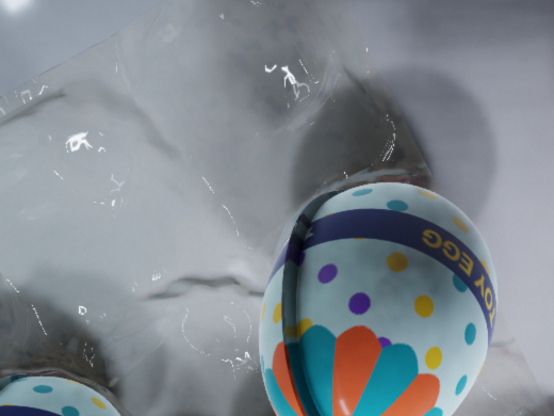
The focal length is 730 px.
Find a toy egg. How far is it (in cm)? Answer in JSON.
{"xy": [341, 356], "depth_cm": 12.4}
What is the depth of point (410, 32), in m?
0.163
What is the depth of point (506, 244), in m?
0.192
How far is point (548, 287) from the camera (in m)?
0.200
